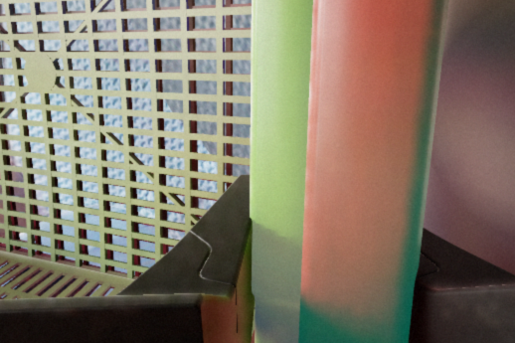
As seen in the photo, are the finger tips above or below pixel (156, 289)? Above.
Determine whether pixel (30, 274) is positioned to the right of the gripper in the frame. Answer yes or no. No.
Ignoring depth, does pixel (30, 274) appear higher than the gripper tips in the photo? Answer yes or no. No.
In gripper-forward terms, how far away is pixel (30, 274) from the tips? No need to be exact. 3 inches.
